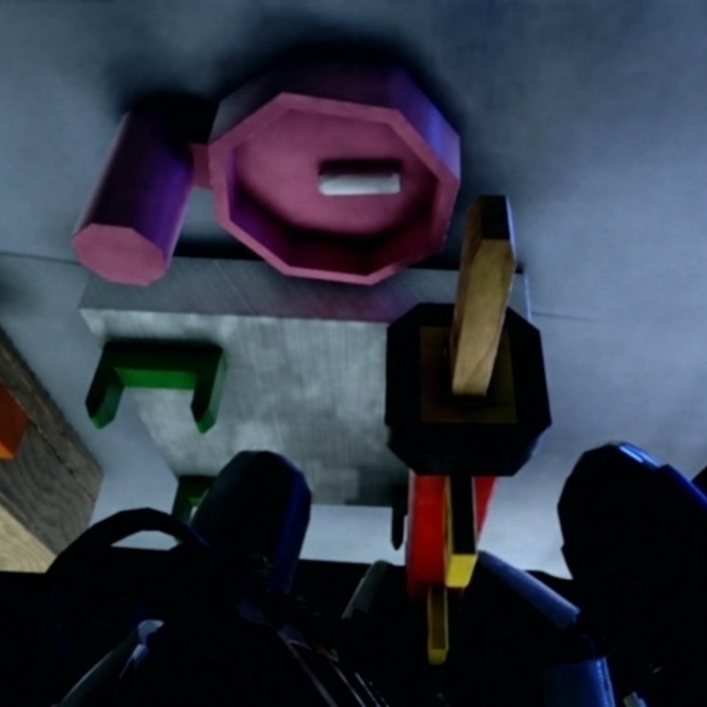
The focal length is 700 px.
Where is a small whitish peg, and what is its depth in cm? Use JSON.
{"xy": [381, 179], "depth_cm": 16.6}
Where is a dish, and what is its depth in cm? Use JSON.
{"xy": [378, 114], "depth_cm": 14.3}
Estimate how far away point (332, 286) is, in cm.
19.7
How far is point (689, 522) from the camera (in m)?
0.120
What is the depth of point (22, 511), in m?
0.256
